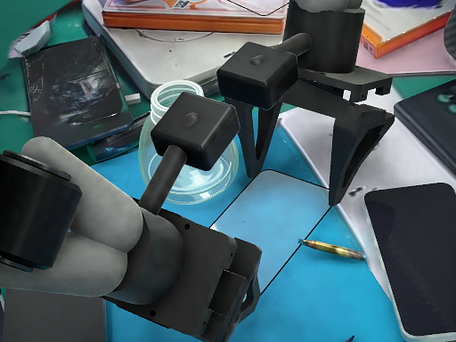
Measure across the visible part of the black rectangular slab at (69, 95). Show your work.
Physical span ≈ 8.3 cm
Edges: (29, 109), (117, 79)
Apparent span = √((117 - 29)² + (109 - 79)²) = 93 px
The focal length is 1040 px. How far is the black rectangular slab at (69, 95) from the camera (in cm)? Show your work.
Depth = focal length × physical span / apparent span = 1040 × 8.3 / 93 = 92.8 cm
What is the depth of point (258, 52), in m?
0.71
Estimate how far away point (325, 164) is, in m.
0.84
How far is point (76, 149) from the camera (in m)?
0.90
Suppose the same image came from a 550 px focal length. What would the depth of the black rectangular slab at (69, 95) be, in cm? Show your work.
Depth = focal length × physical span / apparent span = 550 × 8.3 / 93 = 49.1 cm
